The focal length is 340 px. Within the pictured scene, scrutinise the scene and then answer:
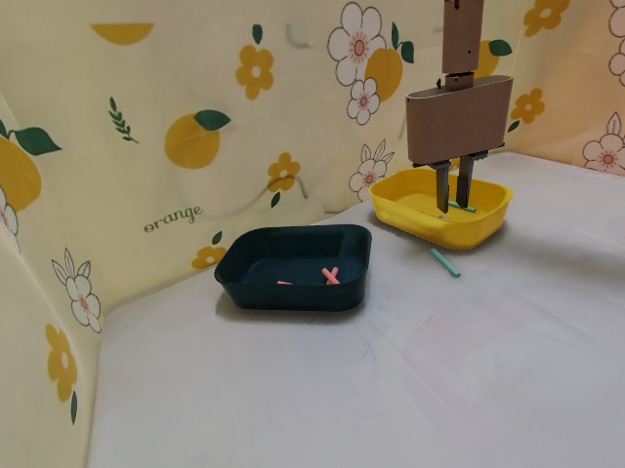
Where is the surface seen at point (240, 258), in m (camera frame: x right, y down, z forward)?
(-0.129, 0.045, 0.616)

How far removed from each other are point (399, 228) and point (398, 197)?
124 mm

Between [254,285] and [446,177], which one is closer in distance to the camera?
[254,285]

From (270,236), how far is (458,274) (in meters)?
0.326

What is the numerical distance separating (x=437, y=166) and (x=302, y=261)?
28.2 cm

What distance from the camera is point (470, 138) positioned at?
19.66 inches

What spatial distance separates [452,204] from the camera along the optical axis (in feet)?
2.292

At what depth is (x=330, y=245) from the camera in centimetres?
61.6

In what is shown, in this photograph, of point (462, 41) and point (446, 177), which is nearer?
point (462, 41)

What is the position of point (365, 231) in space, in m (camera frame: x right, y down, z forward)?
(0.088, -0.004, 0.570)

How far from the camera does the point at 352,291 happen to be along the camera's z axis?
0.478 m

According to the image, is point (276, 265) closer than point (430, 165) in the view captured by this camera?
No

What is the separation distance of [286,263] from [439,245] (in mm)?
276

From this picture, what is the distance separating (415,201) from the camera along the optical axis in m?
0.752

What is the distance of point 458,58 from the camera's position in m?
0.446

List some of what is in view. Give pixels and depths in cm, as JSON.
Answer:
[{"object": "yellow storage box", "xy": [394, 198], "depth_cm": 75.8}, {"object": "dark blue storage box", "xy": [348, 246], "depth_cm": 60.8}]

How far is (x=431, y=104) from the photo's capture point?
0.460 meters

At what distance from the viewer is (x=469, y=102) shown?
47.1 cm
